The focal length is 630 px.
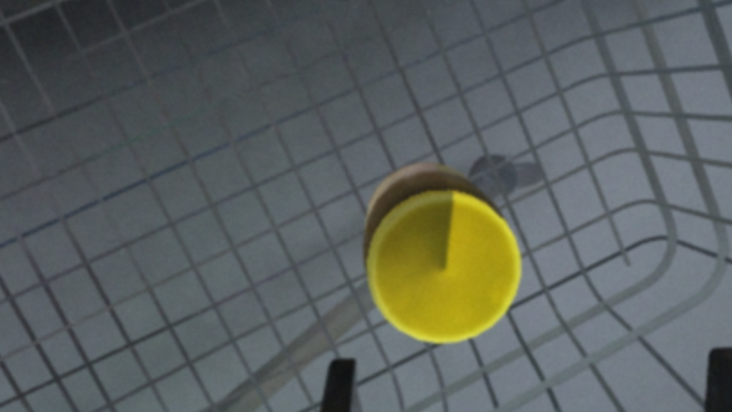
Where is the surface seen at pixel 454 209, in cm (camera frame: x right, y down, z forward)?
(3.6, 0.2, 25.2)

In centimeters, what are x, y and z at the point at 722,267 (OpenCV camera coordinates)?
(17.6, 3.0, 29.6)

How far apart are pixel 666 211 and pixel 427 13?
17.1cm

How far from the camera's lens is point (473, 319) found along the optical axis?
0.852 feet

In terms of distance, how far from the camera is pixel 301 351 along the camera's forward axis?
19.06 inches

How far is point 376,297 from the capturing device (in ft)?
0.848

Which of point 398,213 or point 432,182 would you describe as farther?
point 432,182

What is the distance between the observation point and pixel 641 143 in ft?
1.075

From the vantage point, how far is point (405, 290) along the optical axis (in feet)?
0.848

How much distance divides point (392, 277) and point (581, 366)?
0.118m

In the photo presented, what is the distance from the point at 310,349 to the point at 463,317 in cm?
24.9

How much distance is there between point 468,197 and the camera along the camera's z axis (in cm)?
25.3

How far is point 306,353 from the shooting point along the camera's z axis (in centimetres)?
48.5

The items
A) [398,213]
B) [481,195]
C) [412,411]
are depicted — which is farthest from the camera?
[412,411]

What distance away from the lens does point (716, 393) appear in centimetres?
14.4

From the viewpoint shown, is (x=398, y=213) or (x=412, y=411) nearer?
(x=398, y=213)
